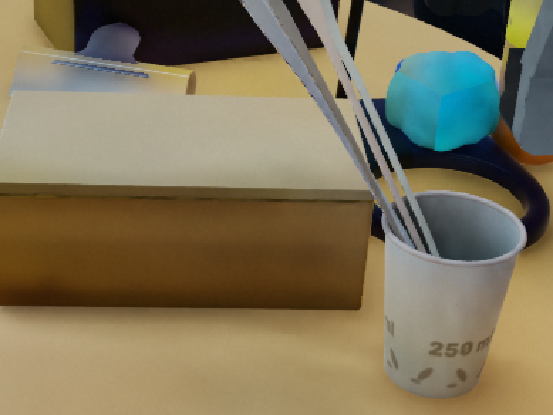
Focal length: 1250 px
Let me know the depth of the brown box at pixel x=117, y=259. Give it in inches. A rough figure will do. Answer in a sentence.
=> I'd say 30 inches.
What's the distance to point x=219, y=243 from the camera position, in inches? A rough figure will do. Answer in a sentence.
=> It's about 30 inches away.
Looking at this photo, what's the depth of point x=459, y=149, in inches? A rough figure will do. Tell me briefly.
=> Looks like 37 inches.
